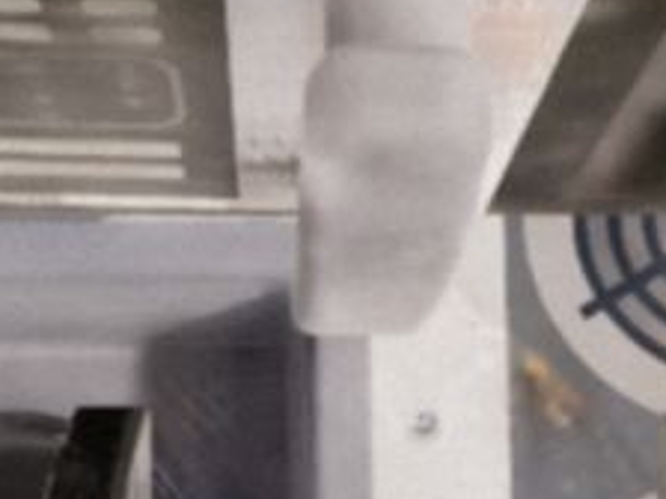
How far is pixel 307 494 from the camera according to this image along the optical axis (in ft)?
1.587

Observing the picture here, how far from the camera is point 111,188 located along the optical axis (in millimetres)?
270

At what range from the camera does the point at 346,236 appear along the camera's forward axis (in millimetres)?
176

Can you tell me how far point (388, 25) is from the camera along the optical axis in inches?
6.39

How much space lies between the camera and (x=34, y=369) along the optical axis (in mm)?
555

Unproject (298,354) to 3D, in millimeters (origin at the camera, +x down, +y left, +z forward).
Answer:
(30, 10, 515)

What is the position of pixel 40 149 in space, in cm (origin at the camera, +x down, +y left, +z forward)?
(-1.4, 4.1, 25.0)

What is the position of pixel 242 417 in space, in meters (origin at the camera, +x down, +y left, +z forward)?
(0.052, 0.028, 0.554)

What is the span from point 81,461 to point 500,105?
95 mm

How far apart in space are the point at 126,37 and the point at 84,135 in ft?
0.136

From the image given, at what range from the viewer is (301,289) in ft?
0.646

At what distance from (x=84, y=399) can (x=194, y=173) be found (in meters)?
0.304

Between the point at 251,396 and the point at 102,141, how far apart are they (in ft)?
1.039

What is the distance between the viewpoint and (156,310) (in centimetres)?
52.3

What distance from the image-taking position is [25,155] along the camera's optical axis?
253 millimetres

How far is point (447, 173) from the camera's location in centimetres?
16.4

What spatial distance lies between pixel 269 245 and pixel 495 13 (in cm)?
30.2
